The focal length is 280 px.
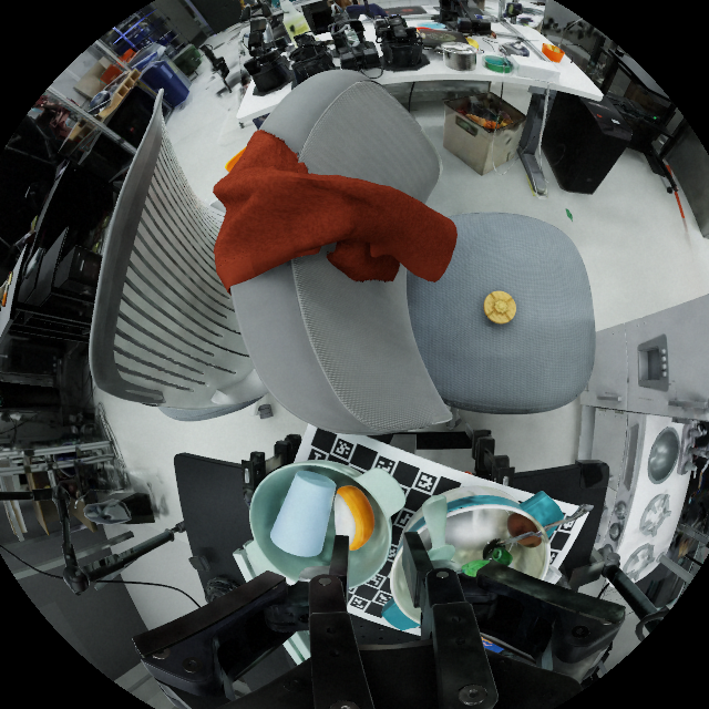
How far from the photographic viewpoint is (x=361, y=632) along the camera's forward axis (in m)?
0.251

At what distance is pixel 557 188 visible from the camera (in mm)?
943

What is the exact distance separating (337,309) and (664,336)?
0.772 m

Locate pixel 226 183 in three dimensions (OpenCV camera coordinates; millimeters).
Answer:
(-94, -126, 165)

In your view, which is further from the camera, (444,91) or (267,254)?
(444,91)

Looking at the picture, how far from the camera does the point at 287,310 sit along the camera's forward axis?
203 millimetres

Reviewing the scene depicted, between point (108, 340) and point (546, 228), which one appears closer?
point (108, 340)

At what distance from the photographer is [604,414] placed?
2.095 feet

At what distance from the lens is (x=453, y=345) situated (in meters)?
0.573

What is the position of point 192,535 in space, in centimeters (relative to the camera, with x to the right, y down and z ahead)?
(-26.7, 29.8, 33.9)

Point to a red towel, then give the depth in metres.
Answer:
(304, 221), 0.179 metres

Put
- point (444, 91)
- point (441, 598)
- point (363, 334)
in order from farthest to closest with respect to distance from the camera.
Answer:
point (444, 91), point (363, 334), point (441, 598)

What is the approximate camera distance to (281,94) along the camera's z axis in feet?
1.845

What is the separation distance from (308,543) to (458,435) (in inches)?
31.69

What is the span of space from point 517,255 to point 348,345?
0.537m

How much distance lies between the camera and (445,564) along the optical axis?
3.54 inches

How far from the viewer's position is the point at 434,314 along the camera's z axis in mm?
591

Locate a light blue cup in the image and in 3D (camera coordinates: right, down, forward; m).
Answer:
(301,531), at (-0.042, 0.141, 0.191)

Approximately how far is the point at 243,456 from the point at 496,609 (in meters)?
1.313
